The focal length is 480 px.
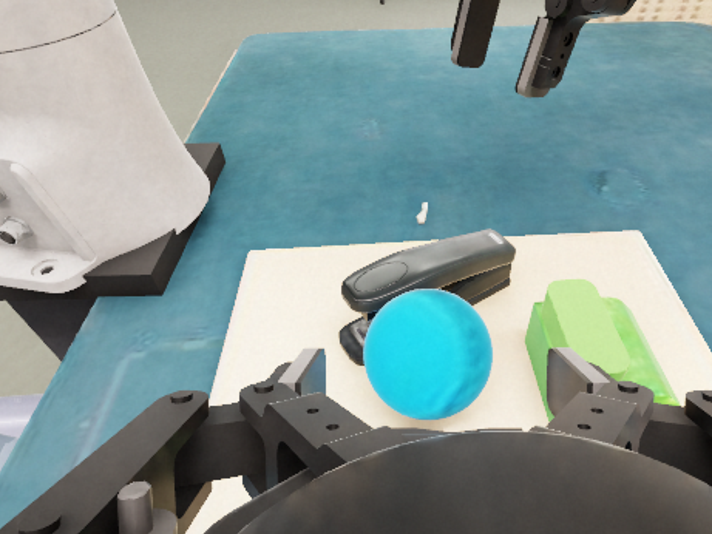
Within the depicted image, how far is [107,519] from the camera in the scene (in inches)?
3.20

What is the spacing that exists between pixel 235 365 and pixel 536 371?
0.18 m

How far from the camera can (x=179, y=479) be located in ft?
0.39

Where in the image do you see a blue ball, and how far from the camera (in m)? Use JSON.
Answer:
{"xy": [422, 351], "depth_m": 0.219}

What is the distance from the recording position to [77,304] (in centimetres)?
39.4

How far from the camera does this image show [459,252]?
0.28m

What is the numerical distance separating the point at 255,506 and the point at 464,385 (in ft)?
0.52

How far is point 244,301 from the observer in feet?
1.10

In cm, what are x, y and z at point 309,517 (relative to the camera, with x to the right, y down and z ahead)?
(-0.4, 2.0, 4.0)

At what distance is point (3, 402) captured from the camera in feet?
2.35

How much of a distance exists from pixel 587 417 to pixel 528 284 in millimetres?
240

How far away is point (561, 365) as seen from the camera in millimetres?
146

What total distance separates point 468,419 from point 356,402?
0.06m

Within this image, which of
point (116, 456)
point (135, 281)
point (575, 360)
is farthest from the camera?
point (135, 281)

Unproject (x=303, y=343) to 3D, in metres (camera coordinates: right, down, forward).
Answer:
(-0.031, 0.047, 0.304)

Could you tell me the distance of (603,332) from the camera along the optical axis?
218 mm

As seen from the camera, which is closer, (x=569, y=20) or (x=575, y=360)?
(x=575, y=360)

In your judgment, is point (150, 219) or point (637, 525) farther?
point (150, 219)
